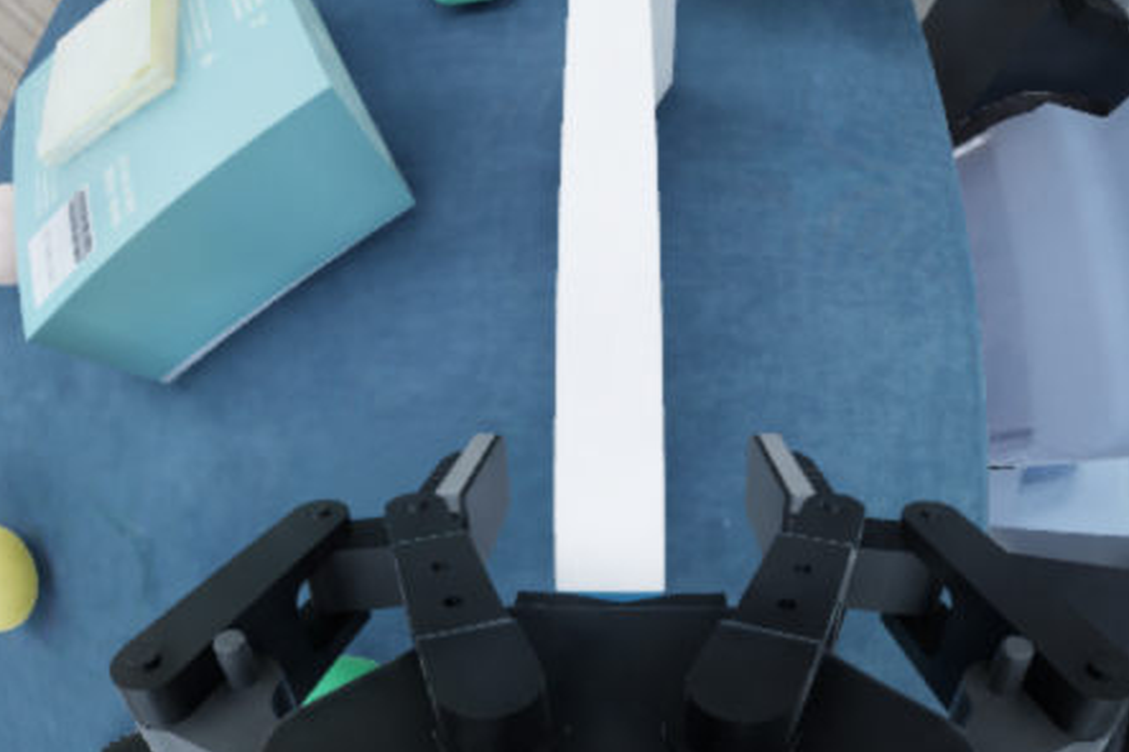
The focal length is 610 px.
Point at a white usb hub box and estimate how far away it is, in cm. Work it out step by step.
Pixel: (628, 411)
Edge pixels: (558, 251), (659, 253)
Apparent size = √((659 - 558)² + (253 - 251)²) = 101 px
Real size ≈ 2.4 cm
Depth = focal length × real size / apparent size = 610 × 2.4 / 101 = 14.5 cm
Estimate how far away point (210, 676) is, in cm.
6.1
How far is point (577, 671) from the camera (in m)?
0.07
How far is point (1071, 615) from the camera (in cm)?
6.4
